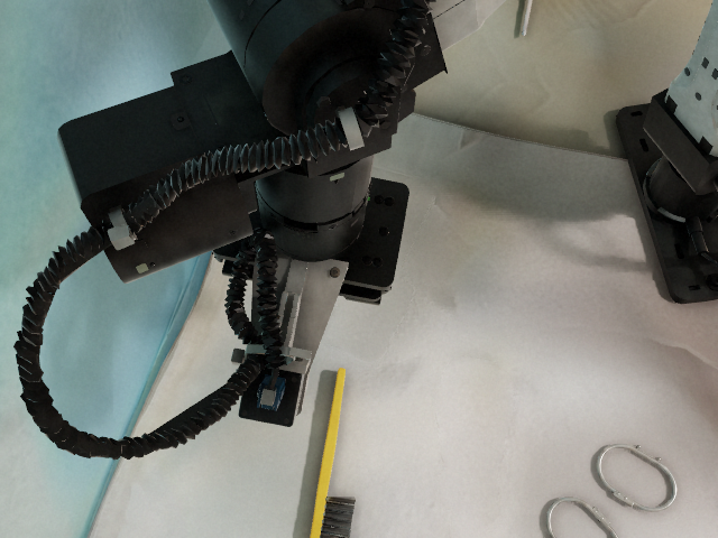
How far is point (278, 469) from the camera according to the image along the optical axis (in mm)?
547

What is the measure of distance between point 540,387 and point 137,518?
1.099ft

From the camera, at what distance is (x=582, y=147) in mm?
657

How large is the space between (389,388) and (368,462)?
6.3 cm

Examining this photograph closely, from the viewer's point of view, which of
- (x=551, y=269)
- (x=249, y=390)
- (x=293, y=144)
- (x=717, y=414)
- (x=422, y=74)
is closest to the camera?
(x=293, y=144)

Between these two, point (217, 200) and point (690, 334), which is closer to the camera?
point (217, 200)

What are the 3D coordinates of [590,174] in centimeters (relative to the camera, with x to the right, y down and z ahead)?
(21.7, -8.9, 64.1)

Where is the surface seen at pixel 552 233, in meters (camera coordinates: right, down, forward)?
(0.176, -0.032, 0.623)

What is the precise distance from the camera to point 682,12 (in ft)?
2.288

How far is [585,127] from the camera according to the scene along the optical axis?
0.665 m

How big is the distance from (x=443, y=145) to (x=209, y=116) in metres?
0.428

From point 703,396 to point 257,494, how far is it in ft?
1.192

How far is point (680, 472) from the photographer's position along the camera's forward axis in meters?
0.532

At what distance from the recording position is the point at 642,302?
584 mm

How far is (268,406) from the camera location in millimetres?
338

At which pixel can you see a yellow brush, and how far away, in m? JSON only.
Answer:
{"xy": [338, 504], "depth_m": 0.524}

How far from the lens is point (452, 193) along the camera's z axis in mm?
644

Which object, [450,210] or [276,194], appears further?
[450,210]
